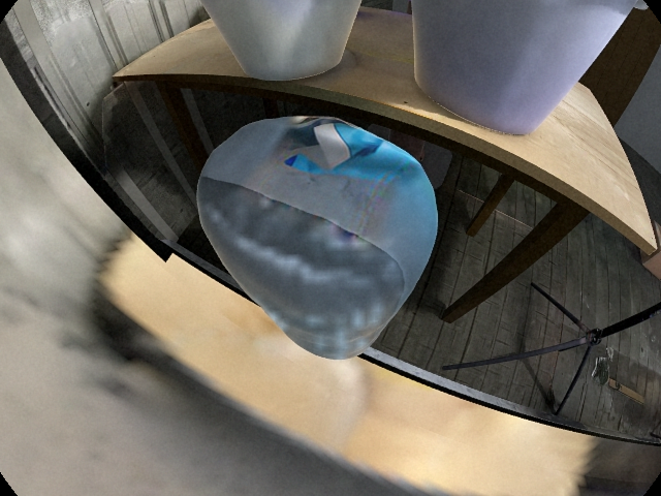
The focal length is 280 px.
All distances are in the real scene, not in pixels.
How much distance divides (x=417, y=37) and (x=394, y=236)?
0.822 feet

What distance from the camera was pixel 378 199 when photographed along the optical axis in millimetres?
255

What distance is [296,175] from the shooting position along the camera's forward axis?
0.266m

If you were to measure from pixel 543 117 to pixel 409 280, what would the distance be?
270 millimetres

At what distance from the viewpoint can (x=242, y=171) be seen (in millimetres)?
277

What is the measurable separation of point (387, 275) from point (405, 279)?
29 millimetres

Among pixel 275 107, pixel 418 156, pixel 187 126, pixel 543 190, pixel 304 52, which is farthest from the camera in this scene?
pixel 418 156

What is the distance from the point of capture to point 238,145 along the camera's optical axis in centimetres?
30.4

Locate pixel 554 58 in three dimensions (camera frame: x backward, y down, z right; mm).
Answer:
(-155, -181, 213)

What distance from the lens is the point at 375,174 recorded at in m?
0.268

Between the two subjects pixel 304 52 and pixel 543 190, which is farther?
pixel 543 190

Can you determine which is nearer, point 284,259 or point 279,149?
point 284,259

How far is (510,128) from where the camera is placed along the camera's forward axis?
0.263 m

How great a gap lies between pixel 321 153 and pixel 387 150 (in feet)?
0.244

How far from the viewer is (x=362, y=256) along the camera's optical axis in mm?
236

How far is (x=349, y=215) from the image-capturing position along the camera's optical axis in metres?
0.246

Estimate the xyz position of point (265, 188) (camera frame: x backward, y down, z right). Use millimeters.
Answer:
(-260, -58, -63)
